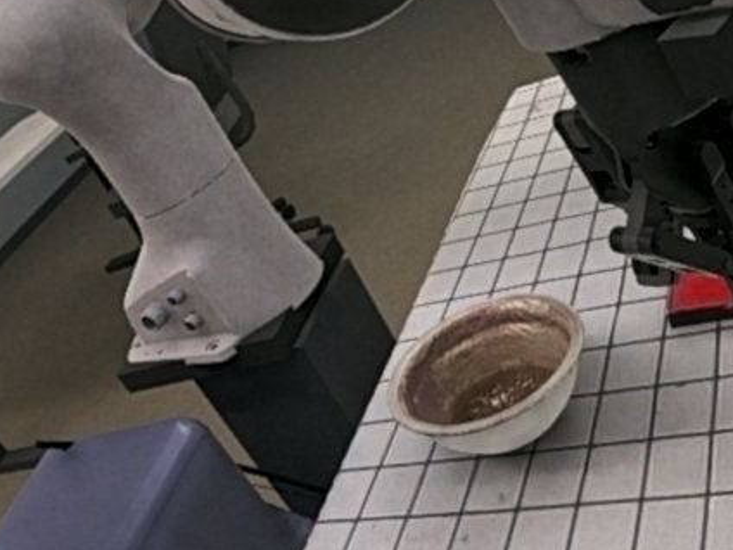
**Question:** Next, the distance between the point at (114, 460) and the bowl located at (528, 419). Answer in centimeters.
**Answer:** Roughly 37.8 centimetres

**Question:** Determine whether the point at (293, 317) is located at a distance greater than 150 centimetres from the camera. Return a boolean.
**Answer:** False

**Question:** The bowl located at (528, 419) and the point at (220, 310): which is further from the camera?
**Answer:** The point at (220, 310)

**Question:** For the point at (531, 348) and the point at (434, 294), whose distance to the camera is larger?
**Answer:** The point at (434, 294)

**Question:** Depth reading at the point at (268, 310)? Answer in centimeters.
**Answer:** Roughly 81.7 centimetres

